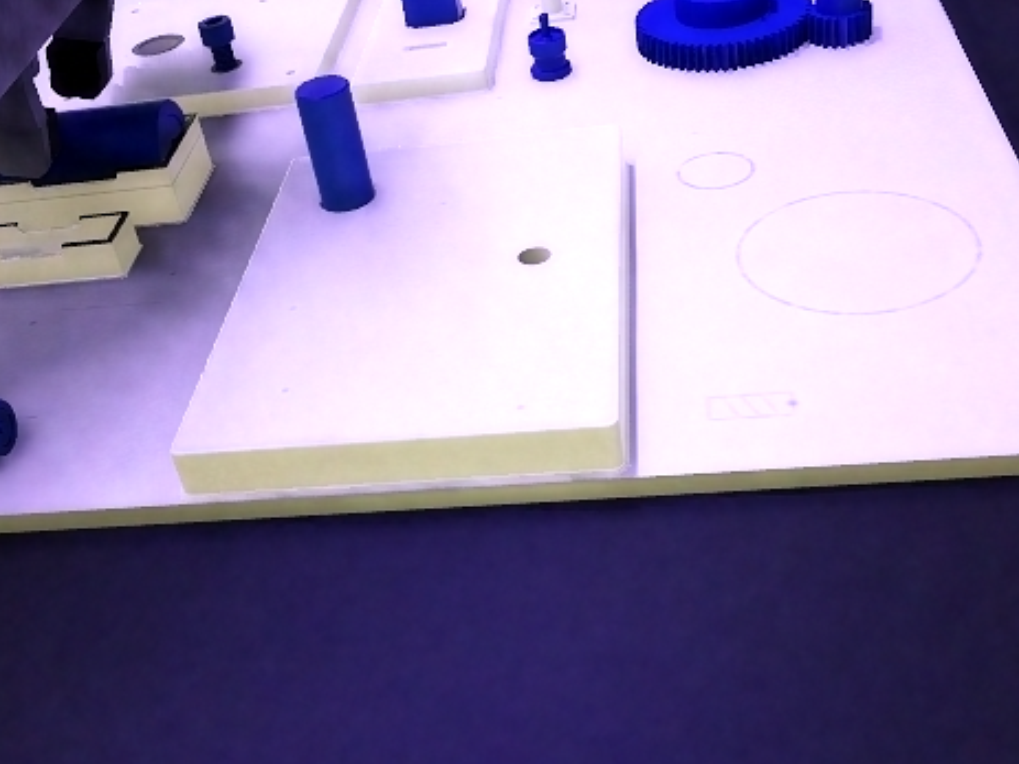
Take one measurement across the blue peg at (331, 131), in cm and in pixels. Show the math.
Real size ≈ 4.0 cm
Endpoints: (318, 77), (352, 210)
Size in the image = sqrt((352 - 318)^2 + (210 - 77)^2) = 137 px
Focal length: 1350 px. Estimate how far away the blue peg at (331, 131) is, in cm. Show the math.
Distance = focal length * real size / size in the image = 1350 * 4.0 / 137 = 39.4 cm
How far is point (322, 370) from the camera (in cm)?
33.4
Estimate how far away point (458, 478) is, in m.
0.31
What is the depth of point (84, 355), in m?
0.39
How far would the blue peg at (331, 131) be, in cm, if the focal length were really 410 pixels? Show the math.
Distance = focal length * real size / size in the image = 410 * 4.0 / 137 = 12.0 cm
